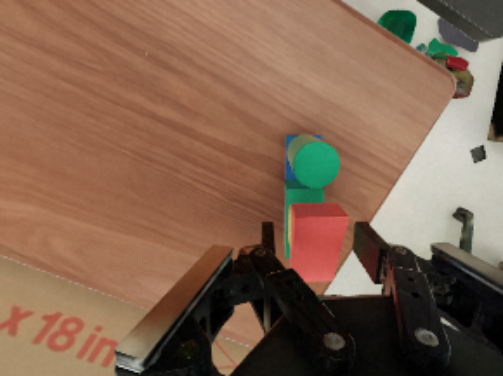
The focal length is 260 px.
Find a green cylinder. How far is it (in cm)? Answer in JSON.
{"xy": [318, 158], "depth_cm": 15.8}
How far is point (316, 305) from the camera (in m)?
0.081
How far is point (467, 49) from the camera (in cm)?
89.2
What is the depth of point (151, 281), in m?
0.263
